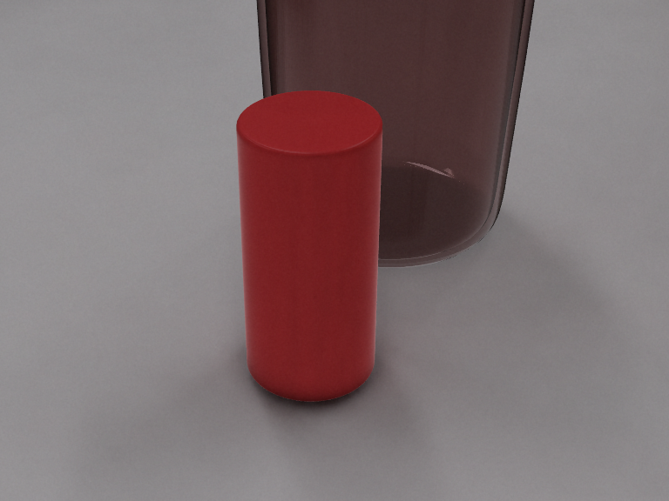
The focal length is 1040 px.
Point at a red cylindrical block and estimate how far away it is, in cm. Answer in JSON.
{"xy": [307, 257], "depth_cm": 19.7}
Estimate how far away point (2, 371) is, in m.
0.229
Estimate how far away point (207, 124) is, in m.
0.328
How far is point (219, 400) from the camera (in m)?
0.219
